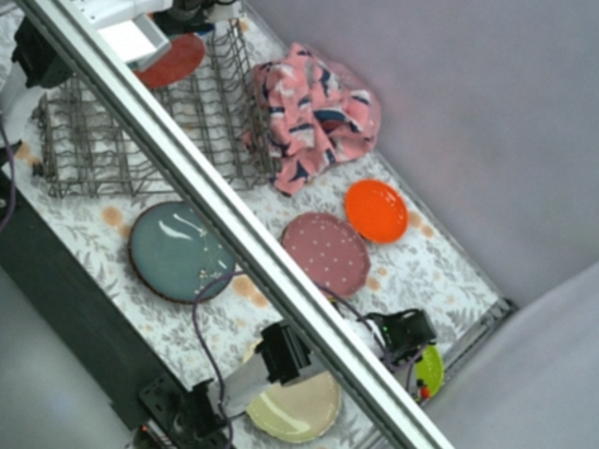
Q: Looking at this photo, what's the depth of the spot at pixel x=227, y=90? Give it in m. Leave out the unit.
A: 2.3
Q: Can you measure the spot at pixel x=227, y=362 to the grey metal dish rack at x=262, y=114? Give it in m. Leave out the unit.
A: 0.5
Q: What's the depth of the spot at pixel x=302, y=165 in this frame? Give it in m. Leave out the unit.
A: 2.2
Q: In this picture, how far from the camera is the grey metal dish rack at x=262, y=114? Give it in m. Leave out the unit.
A: 2.2
Q: depth check: the small orange red plate at x=386, y=219 beyond the spot at pixel x=3, y=338? (yes/no)
A: yes
